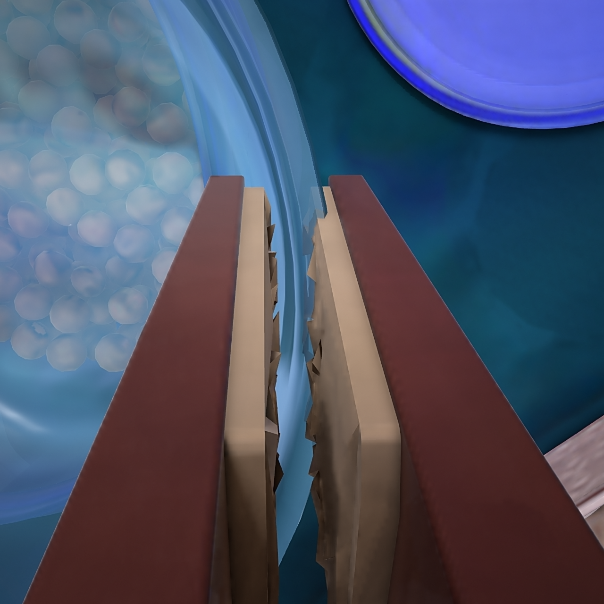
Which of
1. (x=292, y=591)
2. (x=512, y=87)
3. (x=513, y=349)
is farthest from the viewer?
(x=292, y=591)

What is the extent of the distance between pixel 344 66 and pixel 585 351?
19.0 centimetres

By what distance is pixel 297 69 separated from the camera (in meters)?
0.32

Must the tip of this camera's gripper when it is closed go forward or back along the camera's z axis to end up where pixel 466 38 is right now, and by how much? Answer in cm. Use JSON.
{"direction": "forward", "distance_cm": 22.6}

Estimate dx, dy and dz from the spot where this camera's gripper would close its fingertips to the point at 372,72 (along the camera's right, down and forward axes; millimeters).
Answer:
(36, -110, 243)

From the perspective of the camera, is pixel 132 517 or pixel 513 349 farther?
pixel 513 349

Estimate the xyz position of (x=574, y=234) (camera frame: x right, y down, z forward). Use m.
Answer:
(0.134, -0.033, 0.315)

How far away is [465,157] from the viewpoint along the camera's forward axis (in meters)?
0.32

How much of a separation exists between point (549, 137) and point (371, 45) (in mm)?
96

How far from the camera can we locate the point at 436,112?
312 mm

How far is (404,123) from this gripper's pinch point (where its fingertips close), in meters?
0.27

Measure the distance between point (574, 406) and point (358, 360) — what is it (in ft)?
1.11

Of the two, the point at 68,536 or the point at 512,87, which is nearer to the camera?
the point at 68,536

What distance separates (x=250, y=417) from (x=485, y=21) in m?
0.30

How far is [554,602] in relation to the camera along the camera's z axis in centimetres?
2.2

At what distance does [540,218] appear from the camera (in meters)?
0.32

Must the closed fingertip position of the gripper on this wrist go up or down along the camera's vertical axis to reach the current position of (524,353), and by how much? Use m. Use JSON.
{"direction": "down", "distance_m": 0.029}

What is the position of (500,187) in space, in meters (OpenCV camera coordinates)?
(0.098, -0.057, 0.315)

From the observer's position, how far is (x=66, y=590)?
2.2 cm

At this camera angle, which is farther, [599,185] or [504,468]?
[599,185]

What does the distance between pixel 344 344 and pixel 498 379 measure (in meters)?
0.33

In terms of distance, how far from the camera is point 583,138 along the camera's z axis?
0.30 metres

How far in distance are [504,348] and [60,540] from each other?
0.34 m

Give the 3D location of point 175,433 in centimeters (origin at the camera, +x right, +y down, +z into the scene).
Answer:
(-0.6, 0.6, 3.0)

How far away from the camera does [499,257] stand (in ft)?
1.07

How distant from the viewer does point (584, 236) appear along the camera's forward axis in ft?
1.03

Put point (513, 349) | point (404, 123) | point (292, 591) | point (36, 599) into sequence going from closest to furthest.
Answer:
point (36, 599), point (404, 123), point (513, 349), point (292, 591)
